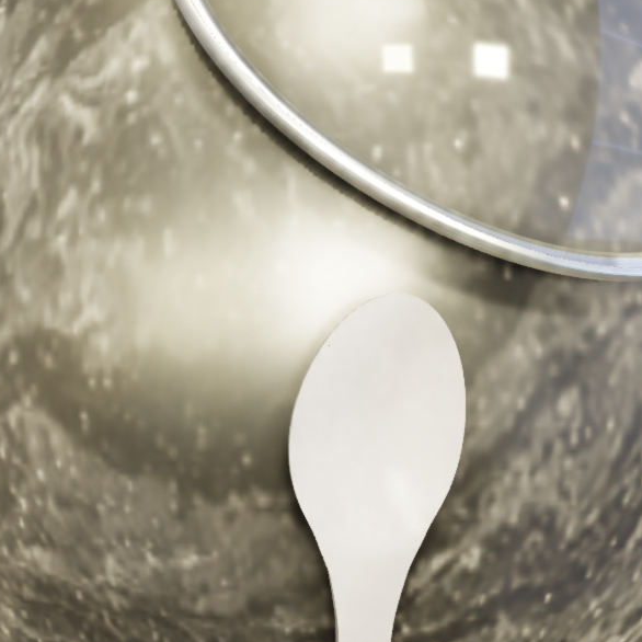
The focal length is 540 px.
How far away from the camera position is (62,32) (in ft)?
0.323

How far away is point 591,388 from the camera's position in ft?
0.345

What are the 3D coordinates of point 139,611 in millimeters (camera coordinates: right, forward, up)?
(-40, 104, -64)

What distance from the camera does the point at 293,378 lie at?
0.338ft

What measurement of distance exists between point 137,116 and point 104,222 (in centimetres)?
2.3

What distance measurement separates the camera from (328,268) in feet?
0.336

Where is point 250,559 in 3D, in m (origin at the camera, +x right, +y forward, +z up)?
(-0.014, 0.104, -0.049)

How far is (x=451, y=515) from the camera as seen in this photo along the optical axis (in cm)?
10.5

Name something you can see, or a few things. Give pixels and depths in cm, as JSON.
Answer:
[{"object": "white spoon", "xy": [380, 408], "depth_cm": 10.1}]

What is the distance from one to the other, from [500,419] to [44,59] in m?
0.122

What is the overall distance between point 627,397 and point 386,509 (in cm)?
5.9

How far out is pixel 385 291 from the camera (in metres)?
0.103

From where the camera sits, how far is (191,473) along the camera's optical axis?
0.103m

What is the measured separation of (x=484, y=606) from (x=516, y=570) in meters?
0.011

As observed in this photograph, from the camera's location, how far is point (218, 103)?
0.100m
